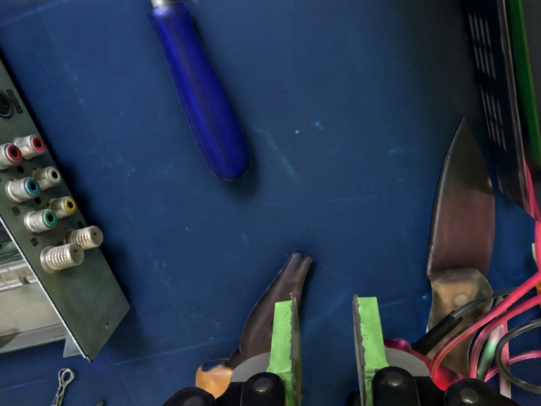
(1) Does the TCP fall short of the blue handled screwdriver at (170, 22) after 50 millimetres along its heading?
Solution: No
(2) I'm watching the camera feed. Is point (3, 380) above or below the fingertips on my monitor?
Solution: Below
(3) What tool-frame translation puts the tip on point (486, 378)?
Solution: Right 86 millimetres, then down 67 millimetres, then forward 39 millimetres
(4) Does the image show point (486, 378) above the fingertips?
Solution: No
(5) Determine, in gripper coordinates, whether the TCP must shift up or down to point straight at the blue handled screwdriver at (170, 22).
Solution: Up
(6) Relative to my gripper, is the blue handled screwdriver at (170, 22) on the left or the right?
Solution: Left
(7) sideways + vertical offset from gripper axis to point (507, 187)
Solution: Right 75 millimetres, then up 43 millimetres
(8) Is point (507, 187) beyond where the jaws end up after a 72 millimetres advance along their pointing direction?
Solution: No
